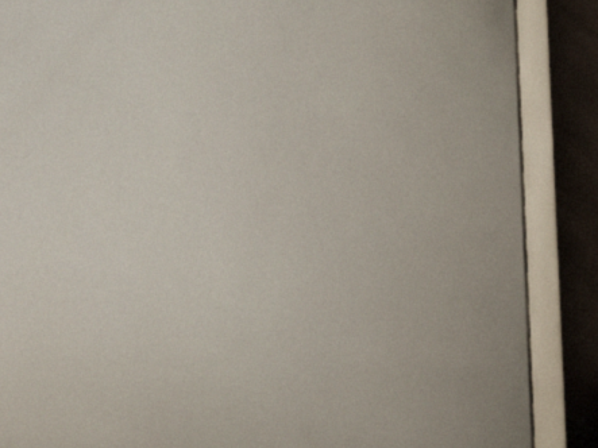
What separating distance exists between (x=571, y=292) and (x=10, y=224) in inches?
2.54

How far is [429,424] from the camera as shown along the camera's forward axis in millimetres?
69

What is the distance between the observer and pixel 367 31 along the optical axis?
7.2cm

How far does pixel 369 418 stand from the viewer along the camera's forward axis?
69 millimetres

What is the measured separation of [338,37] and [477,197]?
2.0 cm

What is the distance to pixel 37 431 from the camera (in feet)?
0.223

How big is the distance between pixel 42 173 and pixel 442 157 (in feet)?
0.121

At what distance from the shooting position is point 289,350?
0.227 feet

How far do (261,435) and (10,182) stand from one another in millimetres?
33

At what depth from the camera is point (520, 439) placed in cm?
6.9

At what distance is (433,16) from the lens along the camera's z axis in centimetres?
7.2

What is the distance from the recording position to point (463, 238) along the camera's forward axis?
2.78 inches

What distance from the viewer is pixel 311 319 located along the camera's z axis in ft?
0.228

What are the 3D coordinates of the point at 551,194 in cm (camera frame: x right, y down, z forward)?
(2.3, -0.3, 7.1)

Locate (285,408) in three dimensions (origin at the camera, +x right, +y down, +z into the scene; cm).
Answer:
(-0.1, 1.7, 6.9)

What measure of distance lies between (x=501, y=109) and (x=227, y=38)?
0.086 ft

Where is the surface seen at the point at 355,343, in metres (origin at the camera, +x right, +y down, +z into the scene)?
(0.005, 0.011, 0.070)
